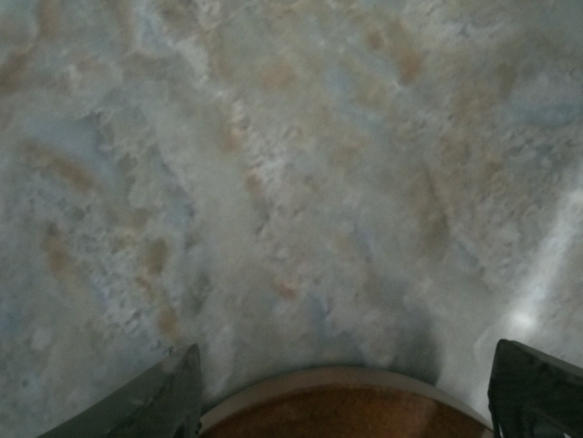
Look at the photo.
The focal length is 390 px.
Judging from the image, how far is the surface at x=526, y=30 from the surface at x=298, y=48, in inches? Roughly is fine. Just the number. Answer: 2
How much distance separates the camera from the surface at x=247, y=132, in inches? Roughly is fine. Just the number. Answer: 4
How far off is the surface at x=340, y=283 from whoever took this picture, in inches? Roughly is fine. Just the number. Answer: 4
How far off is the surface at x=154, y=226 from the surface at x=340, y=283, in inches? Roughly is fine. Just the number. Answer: 2
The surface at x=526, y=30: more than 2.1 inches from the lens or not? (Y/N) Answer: Y
